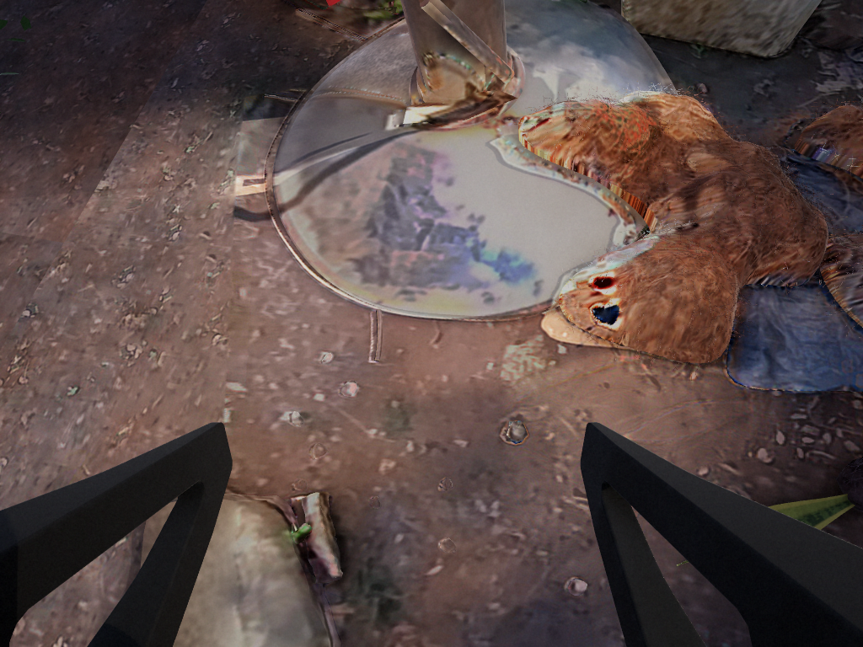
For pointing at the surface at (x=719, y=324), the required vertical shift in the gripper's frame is down.
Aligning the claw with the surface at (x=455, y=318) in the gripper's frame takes 1.3 inches right and 6.2 inches down.
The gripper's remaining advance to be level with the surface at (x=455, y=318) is 16.1 inches.
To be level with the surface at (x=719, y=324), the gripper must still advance 12.2 inches.
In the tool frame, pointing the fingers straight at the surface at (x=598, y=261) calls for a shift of 7.1 inches right and 3.3 inches down.
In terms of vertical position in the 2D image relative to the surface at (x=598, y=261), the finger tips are further down.
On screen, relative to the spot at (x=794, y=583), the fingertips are higher.
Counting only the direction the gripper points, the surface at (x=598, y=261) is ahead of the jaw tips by 15.3 inches.
